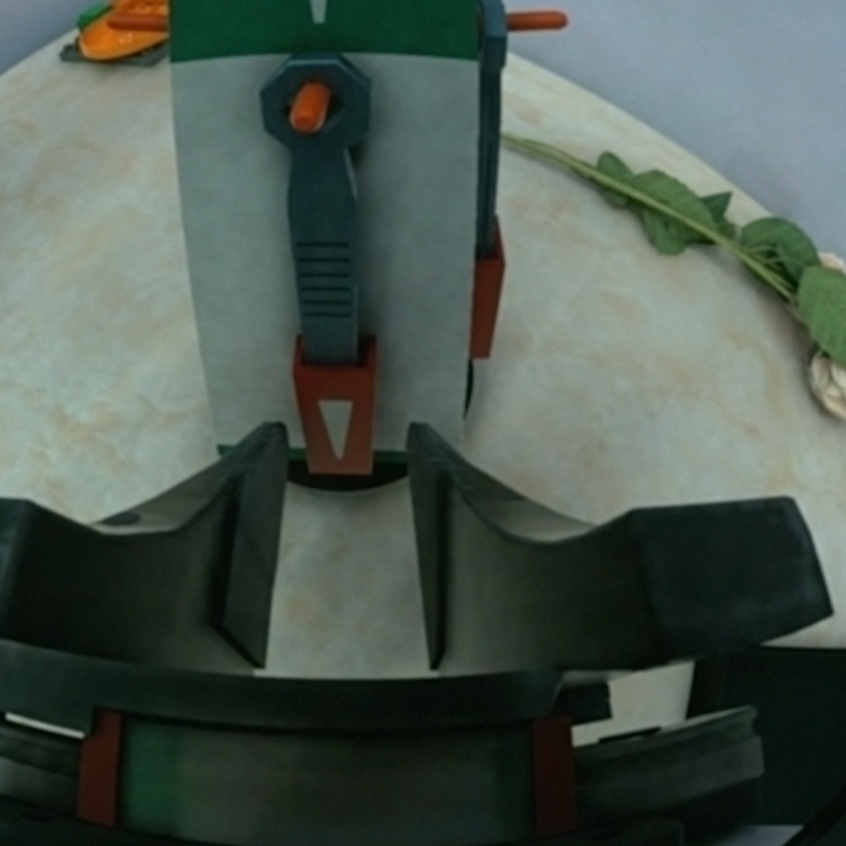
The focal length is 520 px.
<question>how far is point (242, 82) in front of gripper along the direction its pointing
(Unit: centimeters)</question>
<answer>0.6 cm</answer>
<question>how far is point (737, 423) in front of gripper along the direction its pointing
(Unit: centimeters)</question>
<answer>4.3 cm</answer>
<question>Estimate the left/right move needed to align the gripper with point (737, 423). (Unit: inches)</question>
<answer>Right 8.0 in</answer>
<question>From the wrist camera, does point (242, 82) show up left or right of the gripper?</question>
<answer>Left</answer>
